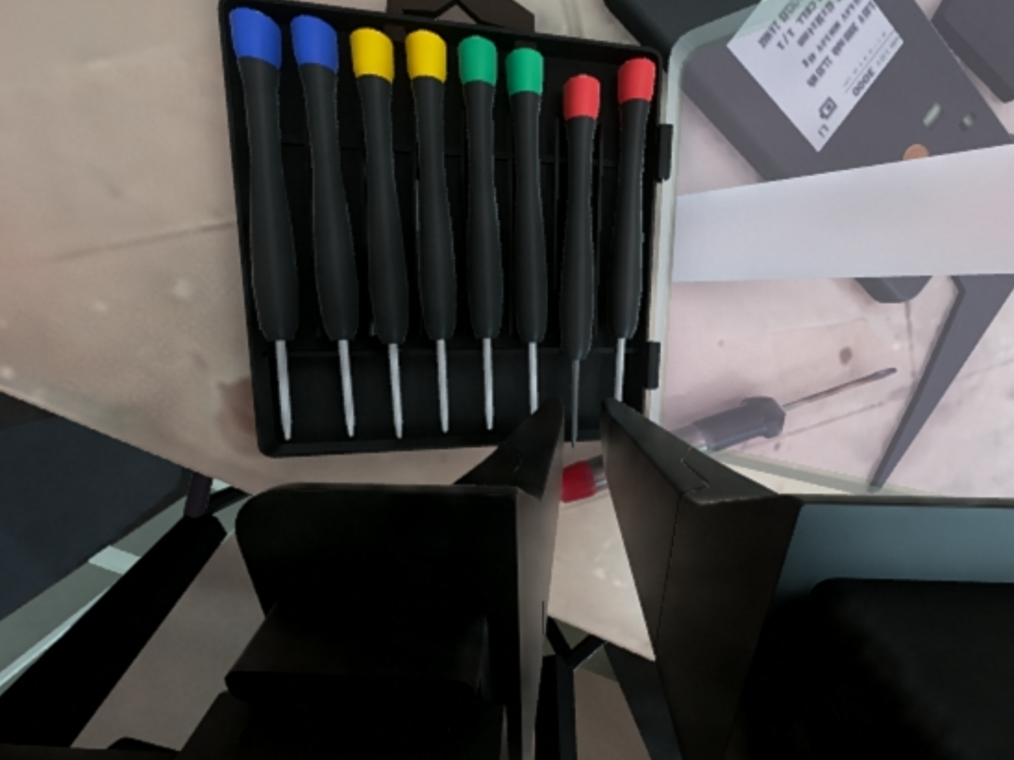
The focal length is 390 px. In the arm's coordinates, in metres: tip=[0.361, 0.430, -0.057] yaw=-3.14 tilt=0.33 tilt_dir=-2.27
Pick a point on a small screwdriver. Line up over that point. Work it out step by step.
Small screwdriver: at (528, 324)
Going straight down, the gripper lands at: (561, 399)
Offset right in the image ~ -0.013 m
Offset up in the image ~ 0.026 m
Image right, in the arm's axes = (cos(yaw), sin(yaw)) = (cos(-3.14), sin(-3.14)) = (-1.000, -0.002)
Image up, in the arm's axes = (-sin(yaw), cos(yaw)) = (0.002, -1.000)
Move = offset right * image right + offset up * image up = -0.013 * (-1.000, -0.002) + 0.026 * (0.002, -1.000) = (0.013, -0.026) m
Goal = tip + move = (0.361, 0.430) + (0.013, -0.026) = (0.374, 0.404) m
Distance to move = sqrt(0.013**2 + (-0.026)**2) = 0.029 m
Lined up to begin with (within 0.02 m)? 0.029 >= 0.02, so no
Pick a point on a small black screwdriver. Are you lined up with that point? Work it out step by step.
Small black screwdriver: at (578, 341)
Going straight down, the gripper lands at: (561, 399)
Offset right in the image ~ 0.002 m
Offset up in the image ~ 0.021 m
Image right, in the arm's axes = (cos(yaw), sin(yaw)) = (cos(-3.14), sin(-3.14)) = (-1.000, -0.002)
Image up, in the arm's axes = (-sin(yaw), cos(yaw)) = (0.002, -1.000)
Move = offset right * image right + offset up * image up = 0.002 * (-1.000, -0.002) + 0.021 * (0.002, -1.000) = (-0.002, -0.021) m
Goal = tip + move = (0.361, 0.430) + (-0.002, -0.021) = (0.359, 0.409) m
Distance to move = sqrt((-0.002)**2 + (-0.021)**2) = 0.021 m
Lined up (within 0.02 m)? 0.021 >= 0.02, so no
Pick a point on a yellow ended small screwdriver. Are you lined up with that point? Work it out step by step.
Yellow ended small screwdriver: at (426, 84)
Going straight down, the gripper lands at: (561, 399)
Offset right in the image ~ -0.041 m
Offset up in the image ~ 0.090 m
Image right, in the arm's axes = (cos(yaw), sin(yaw)) = (cos(-3.14), sin(-3.14)) = (-1.000, -0.002)
Image up, in the arm's axes = (-sin(yaw), cos(yaw)) = (0.002, -1.000)
Move = offset right * image right + offset up * image up = -0.041 * (-1.000, -0.002) + 0.090 * (0.002, -1.000) = (0.041, -0.090) m
Goal = tip + move = (0.361, 0.430) + (0.041, -0.090) = (0.402, 0.340) m
Distance to move = sqrt(0.041**2 + (-0.090)**2) = 0.099 m
Lined up (within 0.02 m)? 0.099 >= 0.02, so no
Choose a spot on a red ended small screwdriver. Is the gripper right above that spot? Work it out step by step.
Red ended small screwdriver: at (624, 248)
Going straight down, the gripper lands at: (561, 399)
Offset right in the image ~ 0.017 m
Offset up in the image ~ 0.049 m
Image right, in the arm's axes = (cos(yaw), sin(yaw)) = (cos(-3.14), sin(-3.14)) = (-1.000, -0.002)
Image up, in the arm's axes = (-sin(yaw), cos(yaw)) = (0.002, -1.000)
Move = offset right * image right + offset up * image up = 0.017 * (-1.000, -0.002) + 0.049 * (0.002, -1.000) = (-0.017, -0.049) m
Goal = tip + move = (0.361, 0.430) + (-0.017, -0.049) = (0.344, 0.381) m
Distance to move = sqrt((-0.017)**2 + (-0.049)**2) = 0.052 m
Lined up (within 0.02 m)? 0.052 >= 0.02, so no
